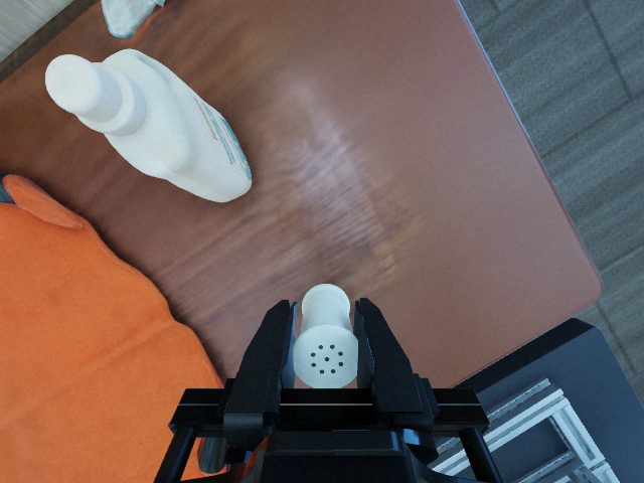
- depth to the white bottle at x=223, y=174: 11.4 cm.
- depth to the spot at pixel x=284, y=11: 14.5 cm.
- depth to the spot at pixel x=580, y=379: 24.3 cm.
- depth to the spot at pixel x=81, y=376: 17.3 cm.
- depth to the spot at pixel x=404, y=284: 16.9 cm.
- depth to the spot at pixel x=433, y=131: 15.4 cm.
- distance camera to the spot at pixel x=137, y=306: 16.7 cm.
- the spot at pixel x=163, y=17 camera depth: 14.5 cm.
